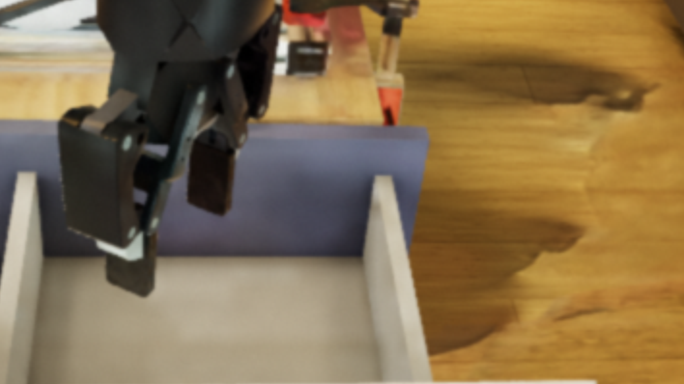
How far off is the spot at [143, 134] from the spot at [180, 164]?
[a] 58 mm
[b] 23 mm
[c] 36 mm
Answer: c
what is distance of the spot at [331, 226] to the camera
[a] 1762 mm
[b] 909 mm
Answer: b
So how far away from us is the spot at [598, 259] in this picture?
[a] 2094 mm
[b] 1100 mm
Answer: a
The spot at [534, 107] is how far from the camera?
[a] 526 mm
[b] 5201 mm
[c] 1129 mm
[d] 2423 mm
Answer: d
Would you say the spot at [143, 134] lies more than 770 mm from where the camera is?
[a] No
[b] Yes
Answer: a
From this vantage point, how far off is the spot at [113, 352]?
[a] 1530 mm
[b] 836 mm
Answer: b
